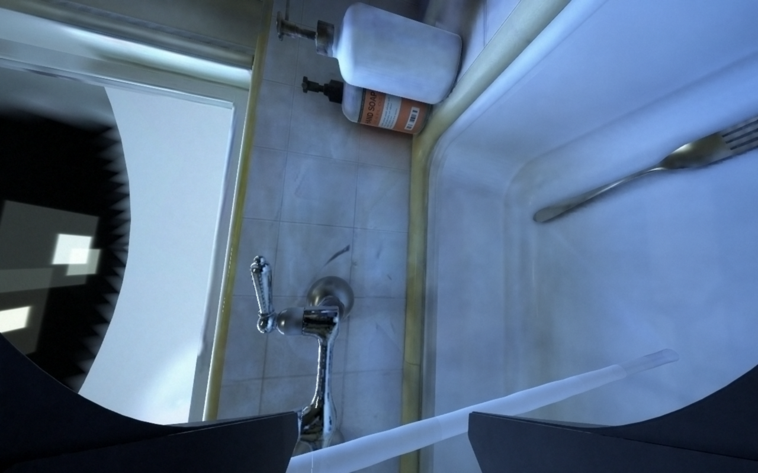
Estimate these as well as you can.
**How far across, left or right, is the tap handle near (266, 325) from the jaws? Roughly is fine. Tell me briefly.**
11 cm left, roughly.

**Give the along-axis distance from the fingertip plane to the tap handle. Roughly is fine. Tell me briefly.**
12 cm from the fingertips.

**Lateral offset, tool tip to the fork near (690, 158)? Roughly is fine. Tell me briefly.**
27 cm right, roughly.

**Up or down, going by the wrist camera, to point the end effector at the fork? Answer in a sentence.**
Move up in the image.

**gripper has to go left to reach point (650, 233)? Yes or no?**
no

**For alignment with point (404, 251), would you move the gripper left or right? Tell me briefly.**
Right, that's it.

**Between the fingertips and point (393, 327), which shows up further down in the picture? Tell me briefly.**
The fingertips are further down in the picture.

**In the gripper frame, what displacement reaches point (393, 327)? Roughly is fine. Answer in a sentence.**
You'd move 2 cm right, 9 cm down and 25 cm forward.

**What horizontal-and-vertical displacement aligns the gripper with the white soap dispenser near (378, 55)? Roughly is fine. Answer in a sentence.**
Shift it 0 cm left and 26 cm up.

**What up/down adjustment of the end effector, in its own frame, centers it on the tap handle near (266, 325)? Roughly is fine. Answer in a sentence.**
Go 2 cm down.

